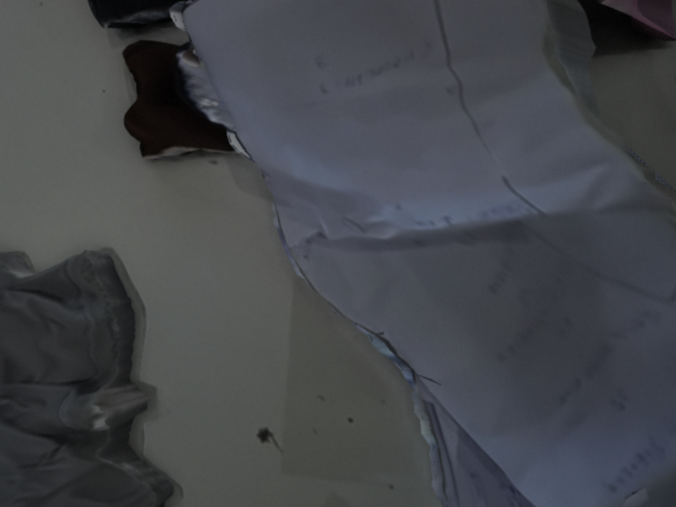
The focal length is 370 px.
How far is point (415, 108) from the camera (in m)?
0.189
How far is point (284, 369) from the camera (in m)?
0.262
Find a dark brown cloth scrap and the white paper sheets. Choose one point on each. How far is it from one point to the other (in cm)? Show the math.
Dark brown cloth scrap: pixel (160, 116), depth ≈ 23.8 cm
White paper sheets: pixel (621, 364), depth ≈ 21.0 cm
Gap across the image ≈ 31.0 cm
Depth gap = 23.8 − 21.0 = 2.8 cm
Distance = √(gap across the image² + depth gap²) = √(31.0² + 2.8²) = 31.1 cm
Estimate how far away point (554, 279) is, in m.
0.208
